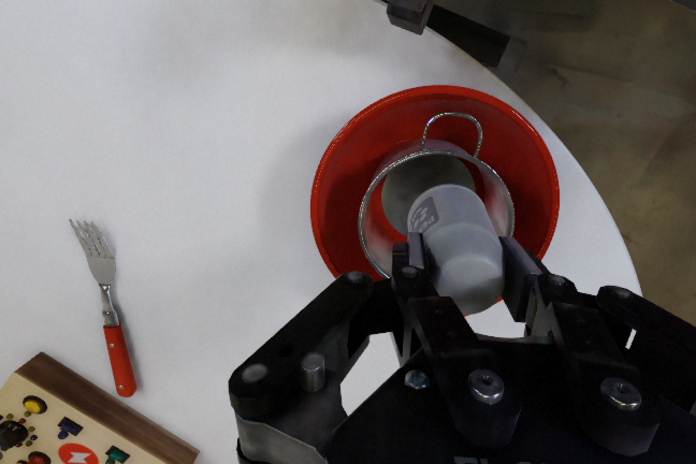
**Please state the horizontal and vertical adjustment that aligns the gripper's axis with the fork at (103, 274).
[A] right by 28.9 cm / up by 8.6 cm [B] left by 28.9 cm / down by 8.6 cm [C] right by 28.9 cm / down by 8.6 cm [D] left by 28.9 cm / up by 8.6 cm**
[B]

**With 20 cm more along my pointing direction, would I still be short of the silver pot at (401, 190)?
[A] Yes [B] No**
[B]

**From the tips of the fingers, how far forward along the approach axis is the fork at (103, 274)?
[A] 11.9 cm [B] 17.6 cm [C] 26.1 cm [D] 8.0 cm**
[A]

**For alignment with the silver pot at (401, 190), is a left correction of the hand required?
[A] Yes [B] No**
[A]

